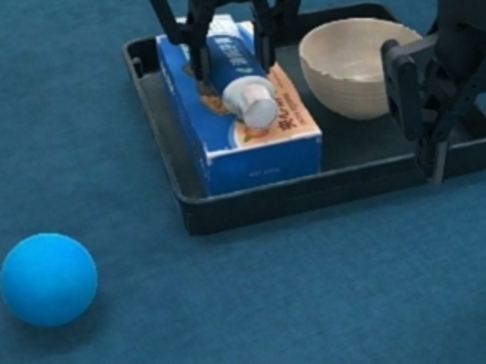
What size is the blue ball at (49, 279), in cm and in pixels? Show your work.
Actual size ≈ 6.4 cm
Endpoints: (0, 279), (96, 279)
Apparent size = 96 − 0 = 96 px
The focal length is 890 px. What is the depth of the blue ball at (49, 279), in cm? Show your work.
Distance = focal length × actual size ÷ apparent size = 890 × 6.4 ÷ 96 = 59.3 cm
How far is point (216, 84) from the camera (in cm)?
72.4
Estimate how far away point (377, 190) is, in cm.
73.9
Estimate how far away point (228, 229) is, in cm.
71.3
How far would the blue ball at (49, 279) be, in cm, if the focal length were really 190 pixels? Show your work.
Distance = focal length × actual size ÷ apparent size = 190 × 6.4 ÷ 96 = 12.7 cm
